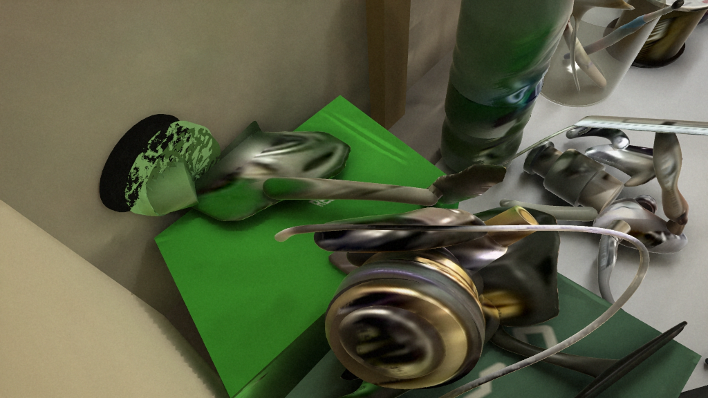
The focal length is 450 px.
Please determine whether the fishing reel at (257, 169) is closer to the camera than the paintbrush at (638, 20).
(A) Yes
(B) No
(A)

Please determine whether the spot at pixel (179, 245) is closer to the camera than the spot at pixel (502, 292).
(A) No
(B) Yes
(A)

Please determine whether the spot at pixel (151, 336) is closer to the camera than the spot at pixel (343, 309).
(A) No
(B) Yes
(A)

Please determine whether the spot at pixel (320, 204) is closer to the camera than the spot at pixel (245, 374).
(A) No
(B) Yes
(A)

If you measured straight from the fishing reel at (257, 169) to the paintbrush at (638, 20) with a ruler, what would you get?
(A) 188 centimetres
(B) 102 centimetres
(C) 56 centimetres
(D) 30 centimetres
(D)

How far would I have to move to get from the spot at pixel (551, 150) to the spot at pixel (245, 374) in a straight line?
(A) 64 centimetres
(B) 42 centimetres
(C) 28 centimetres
(C)

